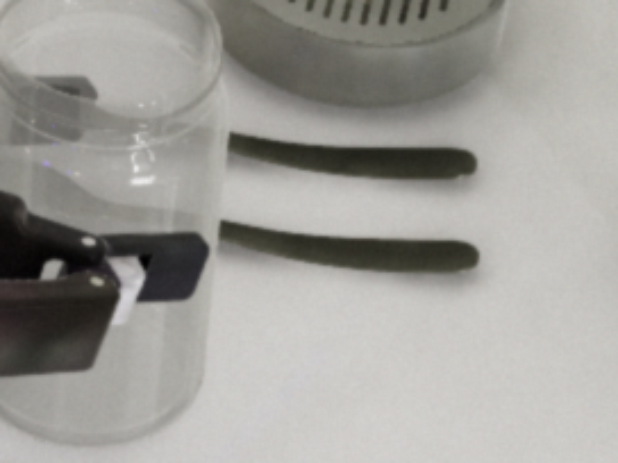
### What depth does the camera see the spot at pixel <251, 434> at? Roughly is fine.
1.13 m.

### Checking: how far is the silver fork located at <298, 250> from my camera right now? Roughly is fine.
1.20 m.

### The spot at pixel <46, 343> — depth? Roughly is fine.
1.02 m.

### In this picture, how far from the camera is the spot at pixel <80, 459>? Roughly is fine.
1.12 m.

